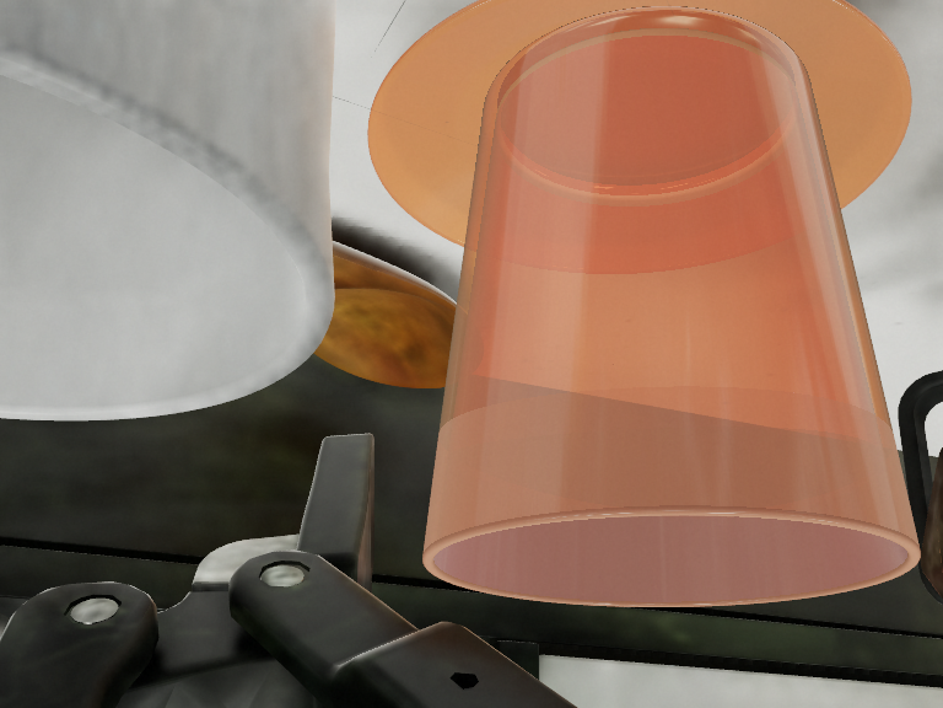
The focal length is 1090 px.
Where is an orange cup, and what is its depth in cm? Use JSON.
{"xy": [663, 452], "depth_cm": 13.7}
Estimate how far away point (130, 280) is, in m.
0.126
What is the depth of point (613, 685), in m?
0.301
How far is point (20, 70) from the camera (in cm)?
6.5
